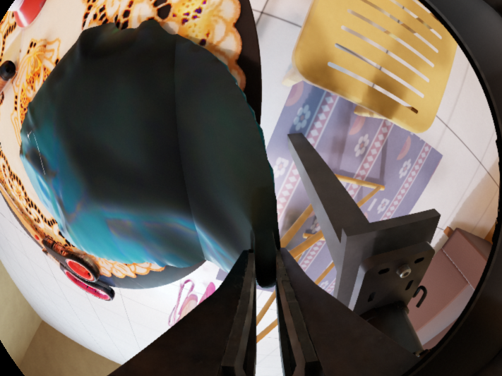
Operator: gripper to the plastic stool at (322,25): go left or go right?
Robot: right
Operator: In this image, is the pink garment at (186,307) less than 20 cm from the tips of the fingers? Reply YES or NO.
Robot: NO.
Operator: How far in front of the tool tip does the plastic stool at (322,25) sit along the gripper's pointing direction, ignoring sideways offset? (in centimeters) Just the number.
Robot: 30.2
